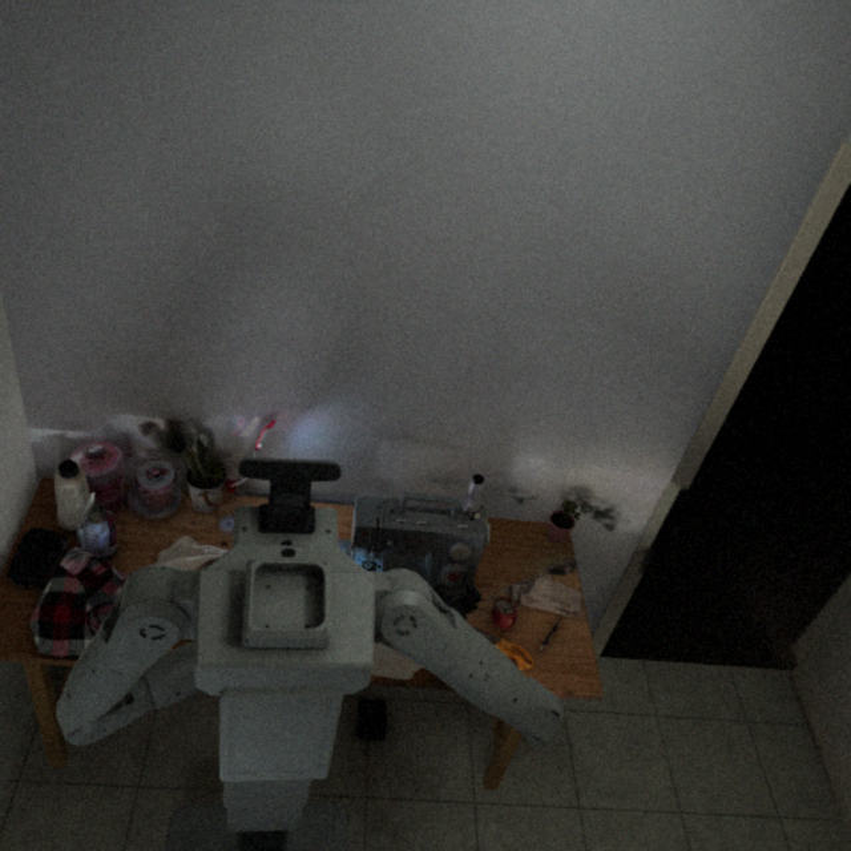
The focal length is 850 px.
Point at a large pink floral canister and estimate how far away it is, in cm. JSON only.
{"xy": [101, 456], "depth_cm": 239.3}
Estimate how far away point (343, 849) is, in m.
2.395
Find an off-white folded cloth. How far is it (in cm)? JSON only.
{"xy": [571, 604], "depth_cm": 248.3}
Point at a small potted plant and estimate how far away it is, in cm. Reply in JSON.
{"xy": [559, 521], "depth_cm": 267.6}
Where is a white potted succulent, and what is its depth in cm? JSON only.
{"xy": [214, 476], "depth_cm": 247.8}
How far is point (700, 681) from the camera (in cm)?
332.3
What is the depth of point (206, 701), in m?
2.924
